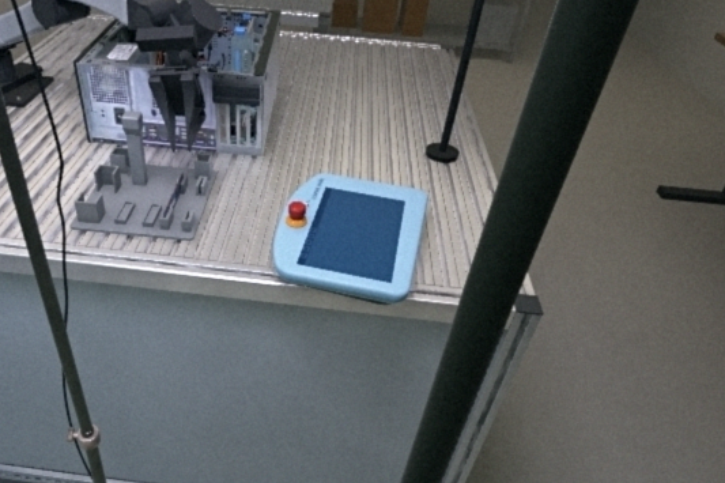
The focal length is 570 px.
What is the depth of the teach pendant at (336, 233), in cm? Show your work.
Real size ≈ 22.4 cm
Endpoints: (278, 222), (417, 250)
Apparent size = √((417 − 278)² + (250 − 222)²) = 142 px
Distance = focal length × real size / apparent size = 570 × 22.4 / 142 = 89.9 cm
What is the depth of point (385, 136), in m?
1.288
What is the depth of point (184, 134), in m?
1.170
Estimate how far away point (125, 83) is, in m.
1.110
